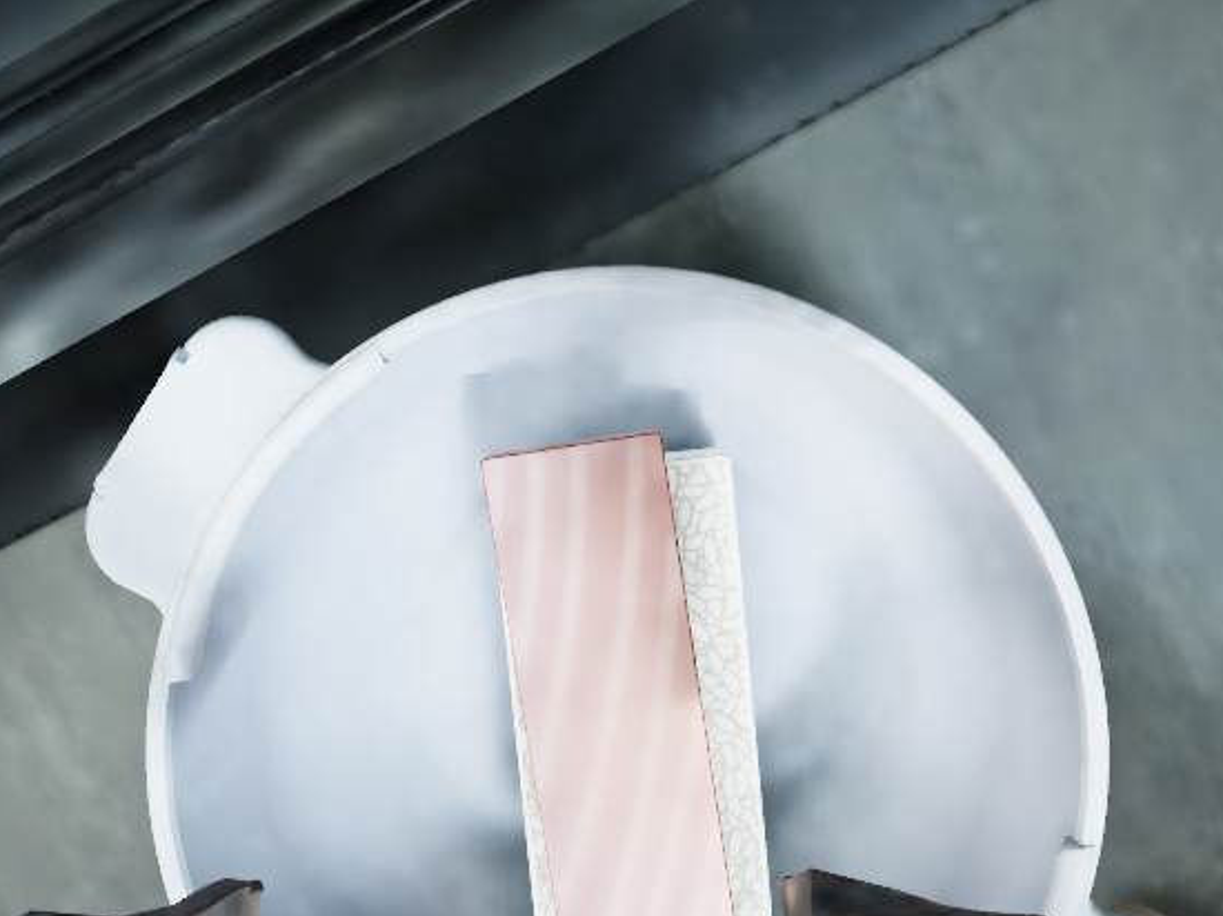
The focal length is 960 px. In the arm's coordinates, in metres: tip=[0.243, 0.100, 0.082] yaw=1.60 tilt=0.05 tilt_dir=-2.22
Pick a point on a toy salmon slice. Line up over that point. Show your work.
Toy salmon slice: at (625, 814)
Going straight down, the gripper lands at: (553, 787)
Offset right in the image ≈ 0.010 m
Offset up in the image ≈ -0.003 m
Image right, in the arm's axes = (cos(yaw), sin(yaw)) = (cos(1.60), sin(1.60)) = (-0.029, 1.000)
Image up, in the arm's axes = (-sin(yaw), cos(yaw)) = (-1.000, -0.029)
Move = offset right * image right + offset up * image up = 0.010 * (-0.029, 1.000) + (-0.003) * (-1.000, -0.029) = (0.003, 0.010) m
Target = tip + move = (0.243, 0.100) + (0.003, 0.010) = (0.246, 0.110) m
Distance to move = sqrt(0.003^2 + 0.010^2) = 0.010 m
Lined up before the move (within 0.02 m)? 0.010 < 0.02, so yes
